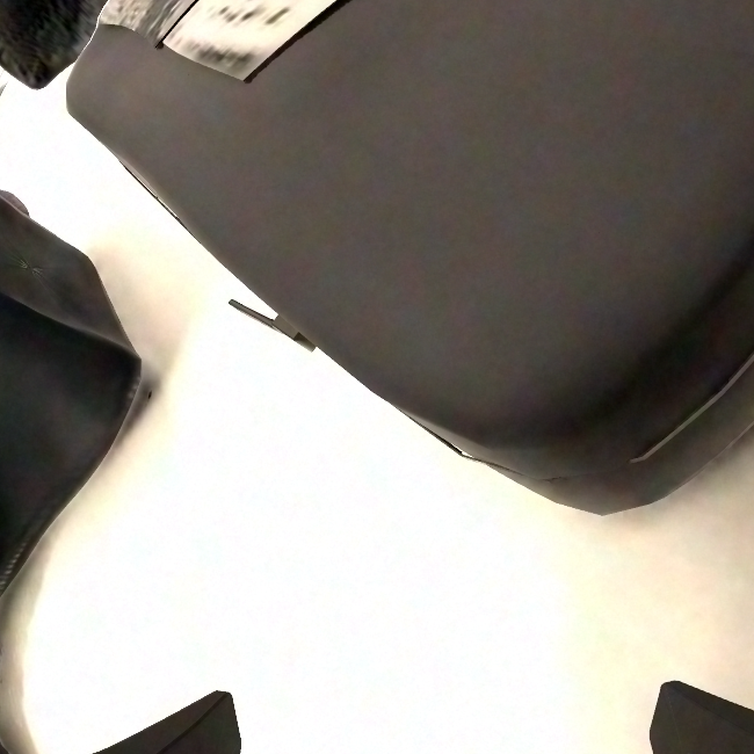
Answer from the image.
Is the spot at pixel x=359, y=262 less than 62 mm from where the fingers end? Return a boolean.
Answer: False
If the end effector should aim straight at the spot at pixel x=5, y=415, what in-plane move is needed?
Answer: Left: 175 mm / up: 21 mm.
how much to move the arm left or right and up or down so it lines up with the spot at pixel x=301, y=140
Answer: Left: 28 mm / up: 103 mm.
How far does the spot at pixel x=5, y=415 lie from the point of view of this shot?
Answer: Roughly 201 mm.
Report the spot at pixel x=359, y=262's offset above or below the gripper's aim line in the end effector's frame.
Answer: Up: 78 mm.
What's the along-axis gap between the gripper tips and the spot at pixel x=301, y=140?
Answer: Roughly 35 mm.
